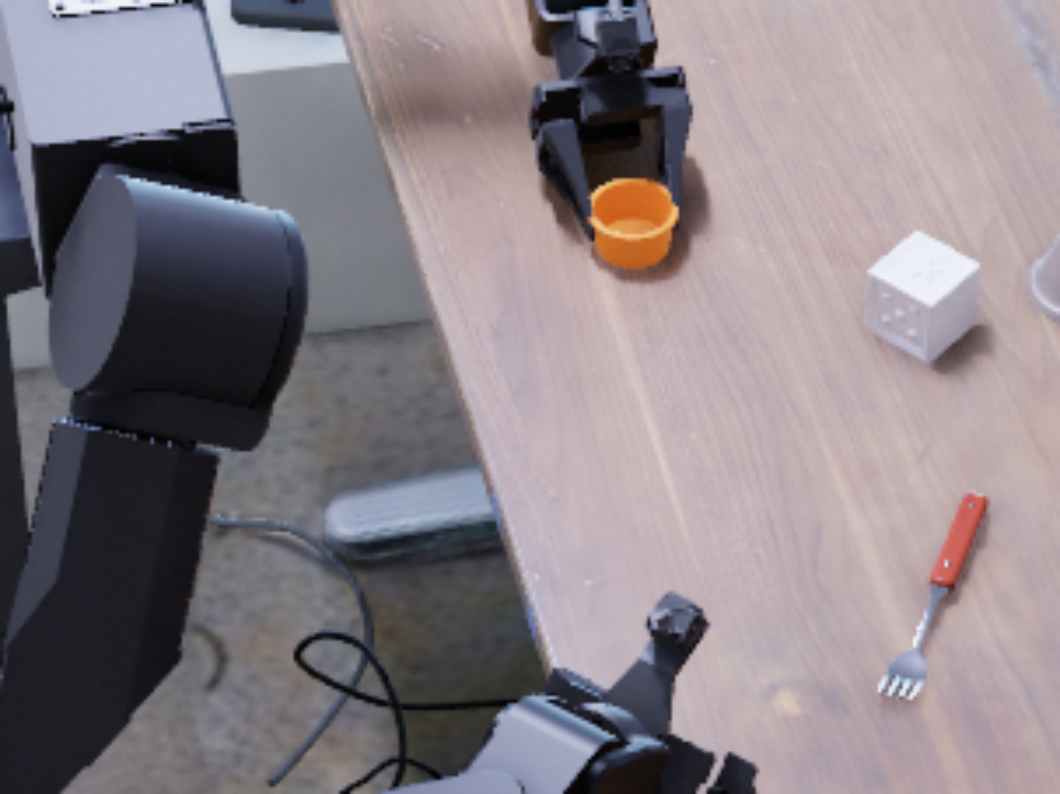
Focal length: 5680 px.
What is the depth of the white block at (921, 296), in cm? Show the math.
True span ≈ 7.4 cm
Edge pixels: (894, 345), (949, 248)
Span in pixels = √((949 − 894)² + (345 − 248)²) = 112 px
Depth = focal length × true span / span in pixels = 5680 × 7.4 / 112 = 375.3 cm
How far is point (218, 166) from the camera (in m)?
3.151
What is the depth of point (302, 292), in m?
3.097
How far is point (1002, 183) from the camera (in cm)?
389.2
